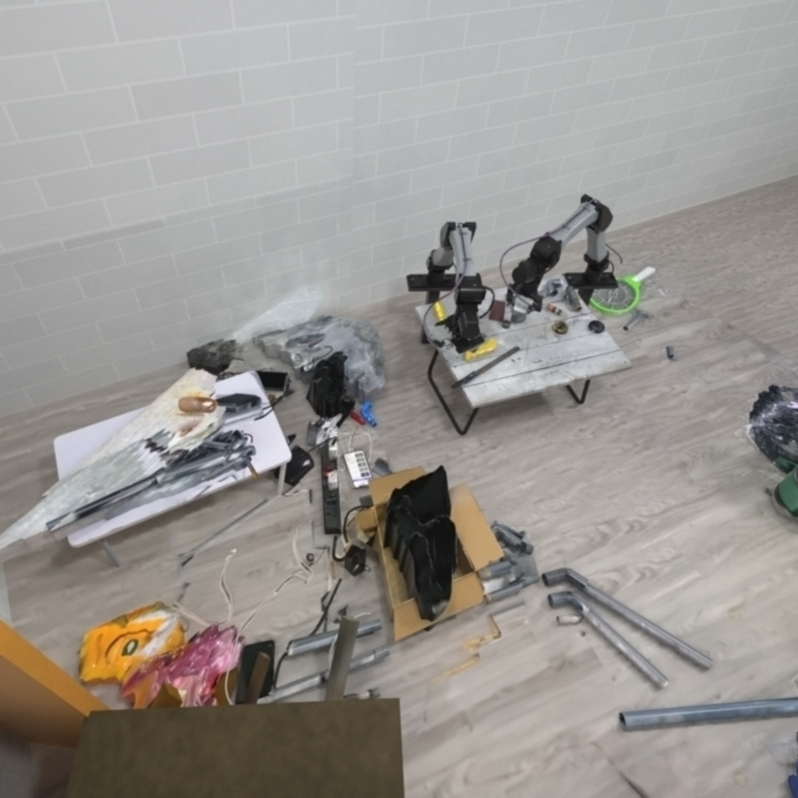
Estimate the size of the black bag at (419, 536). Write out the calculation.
True size ≈ 43.9 cm
Edges: (410, 480), (433, 621)
Apparent size = √((433 − 410)² + (621 − 480)²) = 143 px
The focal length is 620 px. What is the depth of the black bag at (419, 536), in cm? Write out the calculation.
Depth = focal length × true size ÷ apparent size = 620 × 43.9 ÷ 143 = 190.3 cm
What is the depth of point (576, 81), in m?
2.338
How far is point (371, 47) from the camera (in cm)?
185.7
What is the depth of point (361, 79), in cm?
191.5
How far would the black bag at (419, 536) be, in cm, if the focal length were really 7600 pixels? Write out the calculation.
Depth = focal length × true size ÷ apparent size = 7600 × 43.9 ÷ 143 = 2333.1 cm
